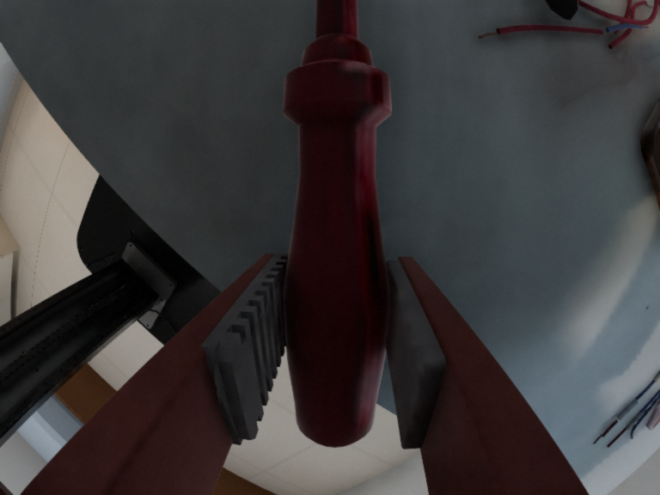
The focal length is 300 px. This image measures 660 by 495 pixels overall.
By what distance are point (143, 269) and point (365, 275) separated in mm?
745

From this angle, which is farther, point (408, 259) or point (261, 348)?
point (408, 259)

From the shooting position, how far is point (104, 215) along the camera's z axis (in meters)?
0.617

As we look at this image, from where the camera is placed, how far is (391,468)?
4.044 feet

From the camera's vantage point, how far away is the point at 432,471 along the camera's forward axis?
2.9 cm

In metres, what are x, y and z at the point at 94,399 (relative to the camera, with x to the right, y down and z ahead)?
(-1.269, 0.816, 1.079)

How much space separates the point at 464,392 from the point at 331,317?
1.27 inches

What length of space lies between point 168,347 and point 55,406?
5.833 ft

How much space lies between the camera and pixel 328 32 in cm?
4.9

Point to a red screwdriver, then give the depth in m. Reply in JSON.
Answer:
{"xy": [327, 101], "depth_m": 0.047}

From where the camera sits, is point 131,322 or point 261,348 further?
point 131,322

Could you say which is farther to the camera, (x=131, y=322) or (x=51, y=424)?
(x=51, y=424)

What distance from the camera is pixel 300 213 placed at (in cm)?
5.7

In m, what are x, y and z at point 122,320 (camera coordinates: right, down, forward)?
(-0.422, 0.149, 0.485)

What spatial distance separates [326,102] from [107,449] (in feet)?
0.183

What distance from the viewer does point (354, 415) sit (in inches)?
2.49

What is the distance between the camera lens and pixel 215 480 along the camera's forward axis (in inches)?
1.17

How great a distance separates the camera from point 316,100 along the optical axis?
0.154ft
